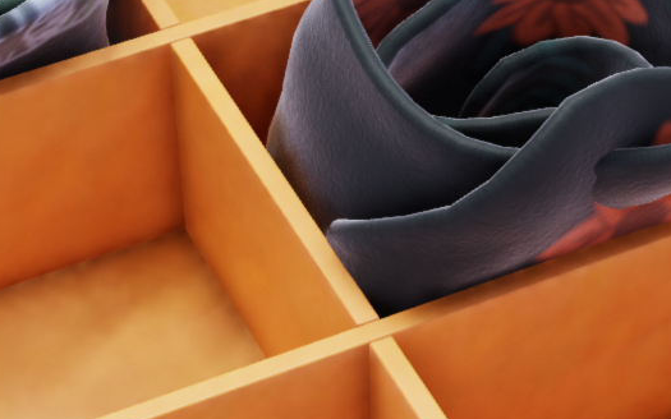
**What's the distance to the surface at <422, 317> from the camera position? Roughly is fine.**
Maybe 0.45 meters.

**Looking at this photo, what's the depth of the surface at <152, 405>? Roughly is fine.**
Looks like 0.44 meters.

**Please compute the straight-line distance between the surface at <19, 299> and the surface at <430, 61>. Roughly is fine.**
Just about 0.08 meters.

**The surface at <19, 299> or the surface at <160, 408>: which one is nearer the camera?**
Pretty sure it's the surface at <160, 408>.

